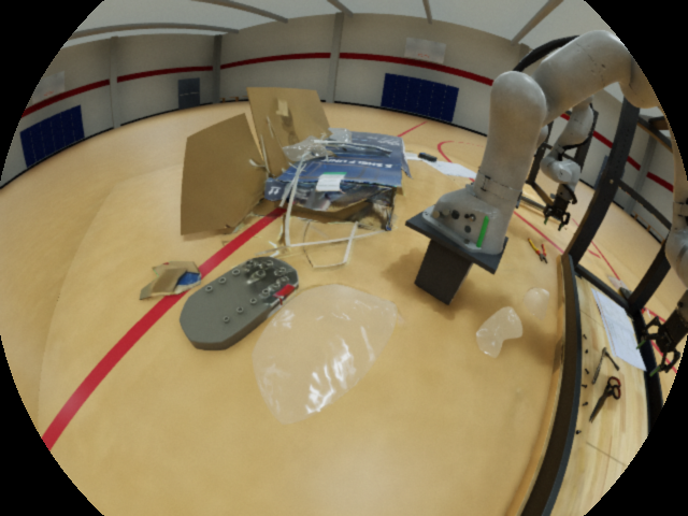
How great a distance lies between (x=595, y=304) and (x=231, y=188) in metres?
1.506

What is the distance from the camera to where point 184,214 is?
682mm

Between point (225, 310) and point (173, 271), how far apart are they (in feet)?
0.841

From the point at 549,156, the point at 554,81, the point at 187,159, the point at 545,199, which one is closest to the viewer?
the point at 554,81

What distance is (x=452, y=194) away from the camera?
520 millimetres

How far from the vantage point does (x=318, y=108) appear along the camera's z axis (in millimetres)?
1489

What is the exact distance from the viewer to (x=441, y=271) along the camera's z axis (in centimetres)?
58.8

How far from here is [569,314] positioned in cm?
53.0

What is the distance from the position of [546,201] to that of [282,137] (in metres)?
2.215

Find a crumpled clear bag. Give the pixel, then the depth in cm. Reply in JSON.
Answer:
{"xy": [349, 341], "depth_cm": 47.3}

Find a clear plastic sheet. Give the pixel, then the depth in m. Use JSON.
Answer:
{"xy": [492, 330], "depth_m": 0.537}

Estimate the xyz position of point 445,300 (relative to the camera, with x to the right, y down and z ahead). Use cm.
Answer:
(27.5, 11.5, 61.2)

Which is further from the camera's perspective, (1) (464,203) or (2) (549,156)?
(2) (549,156)

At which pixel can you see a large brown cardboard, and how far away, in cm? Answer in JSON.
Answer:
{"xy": [216, 160], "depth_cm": 71.1}

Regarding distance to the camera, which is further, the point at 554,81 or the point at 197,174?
the point at 197,174

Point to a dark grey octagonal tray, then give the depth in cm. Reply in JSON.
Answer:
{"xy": [202, 314], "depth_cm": 46.9}

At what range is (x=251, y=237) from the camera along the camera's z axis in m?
0.773

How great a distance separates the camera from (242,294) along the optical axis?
21.03 inches

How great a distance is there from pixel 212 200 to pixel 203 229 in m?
0.102

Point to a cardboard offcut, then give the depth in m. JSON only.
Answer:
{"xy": [184, 277], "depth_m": 0.573}

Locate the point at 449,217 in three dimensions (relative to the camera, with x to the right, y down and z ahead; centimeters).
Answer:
(24.5, -9.3, 52.1)

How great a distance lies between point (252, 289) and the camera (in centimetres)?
54.9
